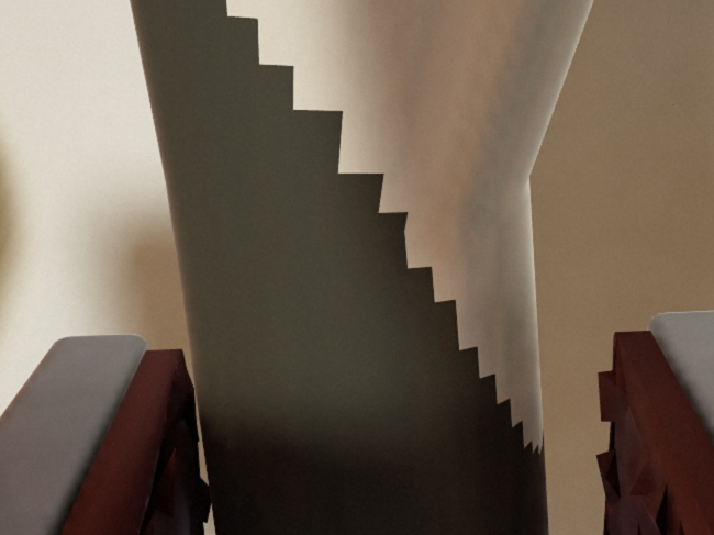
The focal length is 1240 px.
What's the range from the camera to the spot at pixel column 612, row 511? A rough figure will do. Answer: roughly 7 cm
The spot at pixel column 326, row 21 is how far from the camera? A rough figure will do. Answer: roughly 5 cm
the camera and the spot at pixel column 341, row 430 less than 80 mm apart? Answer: yes
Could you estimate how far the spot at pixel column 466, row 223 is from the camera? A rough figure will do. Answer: roughly 6 cm
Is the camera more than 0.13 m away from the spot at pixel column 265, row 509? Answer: no
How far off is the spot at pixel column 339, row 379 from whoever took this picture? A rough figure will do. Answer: roughly 6 cm
